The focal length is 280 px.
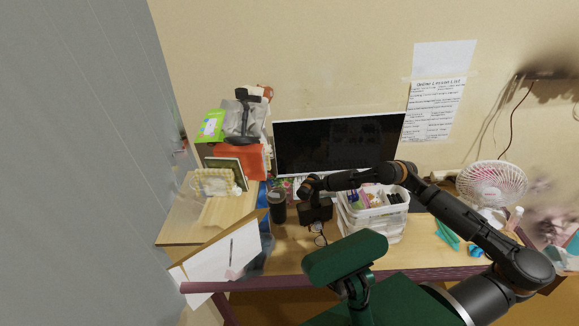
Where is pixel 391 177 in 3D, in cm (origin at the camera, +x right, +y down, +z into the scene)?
(27.5, 3.9, 74.8)

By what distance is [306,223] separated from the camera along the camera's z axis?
112.6 centimetres

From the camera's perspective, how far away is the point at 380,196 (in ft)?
3.732

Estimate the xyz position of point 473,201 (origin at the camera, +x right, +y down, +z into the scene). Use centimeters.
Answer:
(77.9, 16.4, 117.8)

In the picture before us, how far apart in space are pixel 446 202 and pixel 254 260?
77.2cm

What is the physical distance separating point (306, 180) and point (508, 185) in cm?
75.5

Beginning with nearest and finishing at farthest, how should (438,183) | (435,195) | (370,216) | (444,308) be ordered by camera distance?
(444,308)
(435,195)
(370,216)
(438,183)

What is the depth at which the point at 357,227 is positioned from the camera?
1100mm

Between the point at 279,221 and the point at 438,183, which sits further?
the point at 438,183

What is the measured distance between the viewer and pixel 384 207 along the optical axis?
103.9 centimetres

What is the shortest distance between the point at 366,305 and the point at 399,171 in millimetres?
373

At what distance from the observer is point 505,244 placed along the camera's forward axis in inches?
24.81

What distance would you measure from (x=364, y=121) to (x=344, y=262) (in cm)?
74.1

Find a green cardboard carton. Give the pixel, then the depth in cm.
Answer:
[211,134], 110.2 cm

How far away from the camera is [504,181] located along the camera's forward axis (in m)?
1.028

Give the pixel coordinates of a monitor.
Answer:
(327, 141)

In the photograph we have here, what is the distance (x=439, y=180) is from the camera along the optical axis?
1.415 metres

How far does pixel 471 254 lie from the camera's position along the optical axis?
110.0 cm

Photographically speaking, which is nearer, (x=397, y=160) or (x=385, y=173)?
(x=385, y=173)

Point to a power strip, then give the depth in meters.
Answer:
[449, 177], 1.403 meters

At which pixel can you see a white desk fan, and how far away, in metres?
(488, 170), 1.077 metres
